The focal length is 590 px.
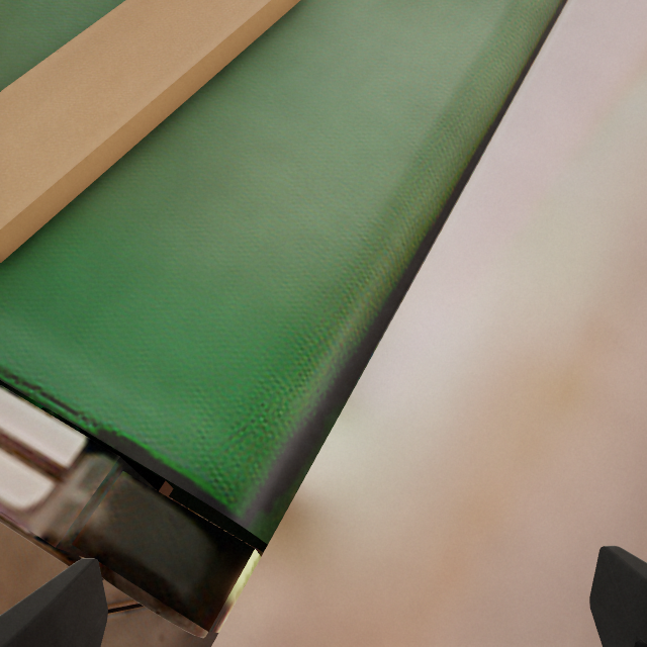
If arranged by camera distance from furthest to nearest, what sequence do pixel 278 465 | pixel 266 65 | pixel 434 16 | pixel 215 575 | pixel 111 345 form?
pixel 434 16 → pixel 266 65 → pixel 111 345 → pixel 278 465 → pixel 215 575

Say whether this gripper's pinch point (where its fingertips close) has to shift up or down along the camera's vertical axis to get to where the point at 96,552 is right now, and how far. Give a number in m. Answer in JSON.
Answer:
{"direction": "down", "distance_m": 0.052}

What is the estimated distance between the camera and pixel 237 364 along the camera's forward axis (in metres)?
0.292

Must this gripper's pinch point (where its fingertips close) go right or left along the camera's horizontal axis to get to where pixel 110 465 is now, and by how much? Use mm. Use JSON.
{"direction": "left", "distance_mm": 98}

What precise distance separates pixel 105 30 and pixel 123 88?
0.058 m

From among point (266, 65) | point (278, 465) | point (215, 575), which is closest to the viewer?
point (215, 575)

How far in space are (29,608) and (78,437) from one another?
190 mm

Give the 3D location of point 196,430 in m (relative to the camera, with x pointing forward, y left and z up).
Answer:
(0.276, 0.060, -0.050)

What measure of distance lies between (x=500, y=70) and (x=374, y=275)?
19.5 centimetres

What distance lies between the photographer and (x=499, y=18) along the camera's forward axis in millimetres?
423

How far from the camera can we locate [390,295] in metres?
0.326

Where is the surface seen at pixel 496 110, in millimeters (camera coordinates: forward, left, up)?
(397, -118, 144)

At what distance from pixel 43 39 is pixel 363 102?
0.751ft

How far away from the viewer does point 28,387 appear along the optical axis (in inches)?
11.22

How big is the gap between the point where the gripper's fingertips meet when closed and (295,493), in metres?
0.180

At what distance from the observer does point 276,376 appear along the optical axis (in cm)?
28.9

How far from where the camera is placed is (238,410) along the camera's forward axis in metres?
0.280

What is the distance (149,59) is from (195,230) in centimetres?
12.8

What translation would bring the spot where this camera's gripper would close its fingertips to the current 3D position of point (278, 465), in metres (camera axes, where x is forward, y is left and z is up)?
(0.170, 0.025, -0.020)

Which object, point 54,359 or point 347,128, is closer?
point 54,359

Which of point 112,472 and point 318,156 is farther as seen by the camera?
point 318,156

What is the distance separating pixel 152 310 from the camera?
1.004 ft

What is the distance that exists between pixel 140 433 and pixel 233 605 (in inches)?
3.50

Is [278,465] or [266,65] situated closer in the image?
[278,465]

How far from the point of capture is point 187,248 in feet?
1.066

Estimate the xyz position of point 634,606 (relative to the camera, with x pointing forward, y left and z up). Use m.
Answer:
(0.091, -0.048, -0.044)

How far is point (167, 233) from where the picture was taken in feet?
1.082
